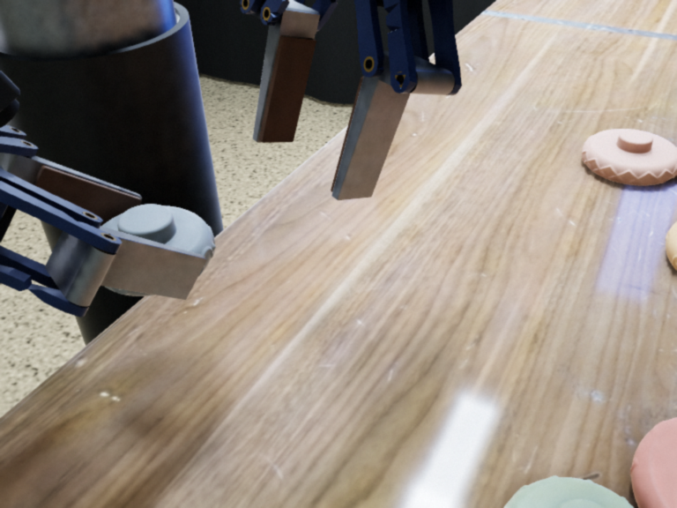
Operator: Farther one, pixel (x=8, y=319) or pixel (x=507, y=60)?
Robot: Pixel (x=8, y=319)
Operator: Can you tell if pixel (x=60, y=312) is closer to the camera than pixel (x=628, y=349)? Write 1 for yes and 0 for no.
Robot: 0
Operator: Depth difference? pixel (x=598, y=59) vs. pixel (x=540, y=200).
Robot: Approximately 8.9 inches
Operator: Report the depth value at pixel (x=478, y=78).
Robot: Approximately 27.5 inches
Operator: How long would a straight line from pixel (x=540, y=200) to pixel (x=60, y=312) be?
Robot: Approximately 60.2 inches
